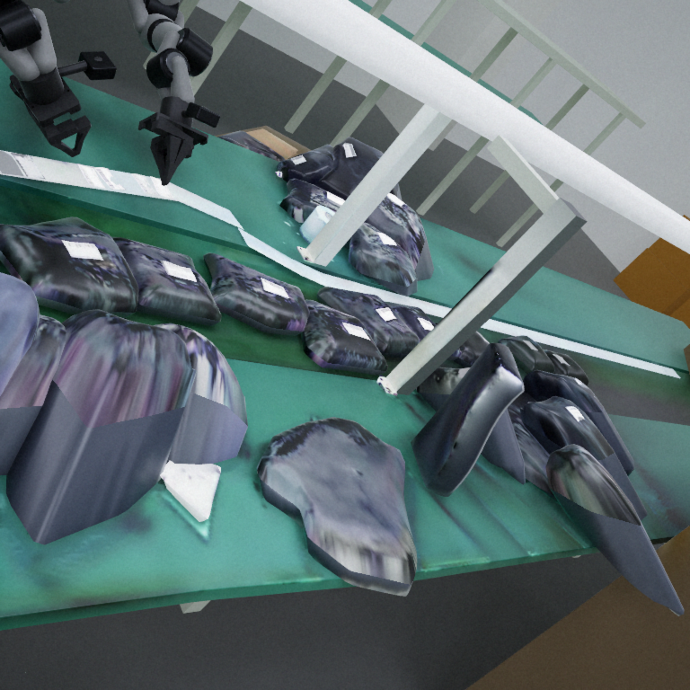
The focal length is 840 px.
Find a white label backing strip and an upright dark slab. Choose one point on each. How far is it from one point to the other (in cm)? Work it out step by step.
White label backing strip: pixel (73, 173), depth ~ 140.0 cm
Upright dark slab: pixel (489, 381), depth ~ 134.5 cm
Difference in the image plane ~ 76.9 cm
Depth difference = 140.0 - 134.5 = 5.5 cm
Straight-line distance = sqrt(difference in the image plane**2 + depth difference**2) = sqrt(76.9**2 + 5.5**2) = 77.1 cm
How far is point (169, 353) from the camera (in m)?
1.04
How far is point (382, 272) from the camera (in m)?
1.91
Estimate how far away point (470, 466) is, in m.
1.40
